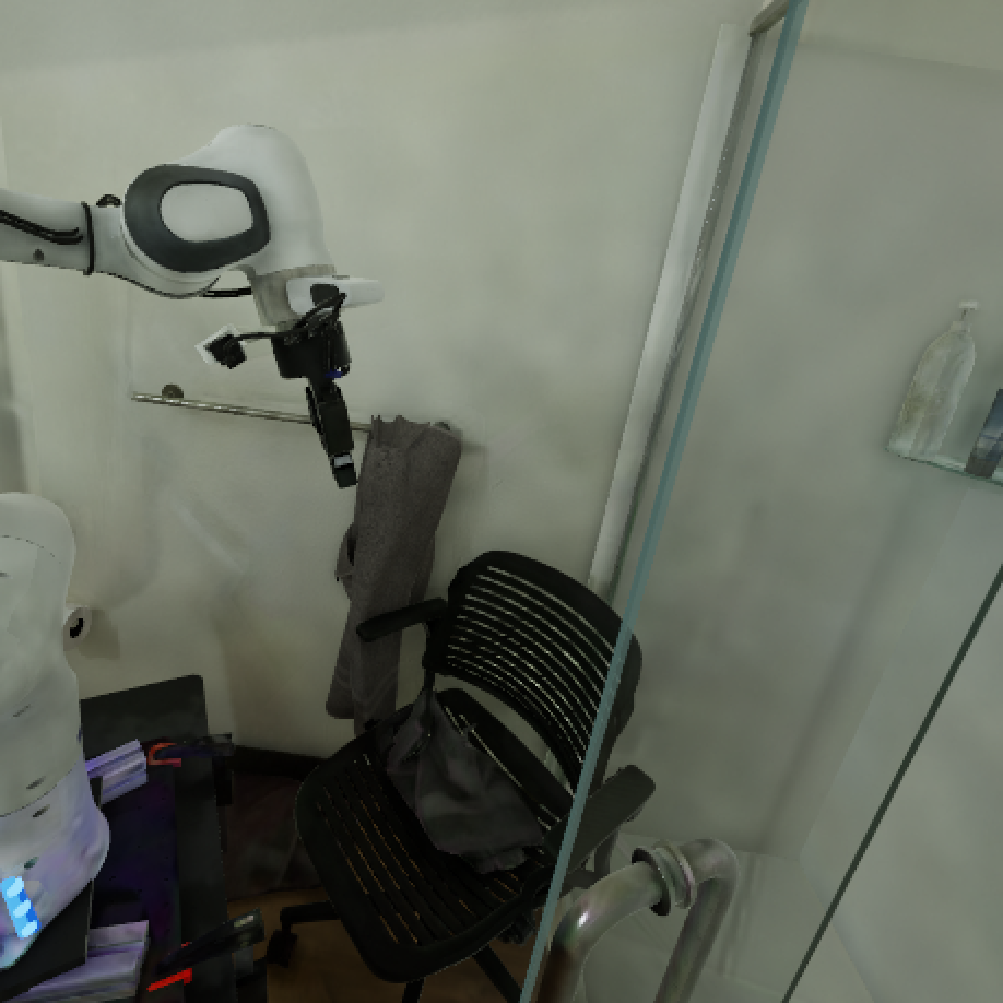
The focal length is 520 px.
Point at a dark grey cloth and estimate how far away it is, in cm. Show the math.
Pixel: (449, 768)
Edges: (415, 814), (495, 761)
Span in the image = sqrt((495 - 415)^2 + (814 - 761)^2) = 96 px
True span: about 19.3 cm
Distance = focal length * true span / span in the image = 520 * 19.3 / 96 = 104.5 cm
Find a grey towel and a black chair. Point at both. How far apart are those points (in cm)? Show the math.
Grey towel: at (390, 569), depth: about 111.5 cm
Black chair: at (425, 960), depth: about 75.7 cm
Gap across the image: about 48.5 cm
Depth gap = 111.5 - 75.7 = 35.8 cm
Straight-line distance = sqrt(gap across the image^2 + depth gap^2) = sqrt(48.5^2 + 35.8^2) = 60.3 cm
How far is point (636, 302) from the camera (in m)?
1.07
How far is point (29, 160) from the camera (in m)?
1.04
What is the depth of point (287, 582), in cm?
129.9
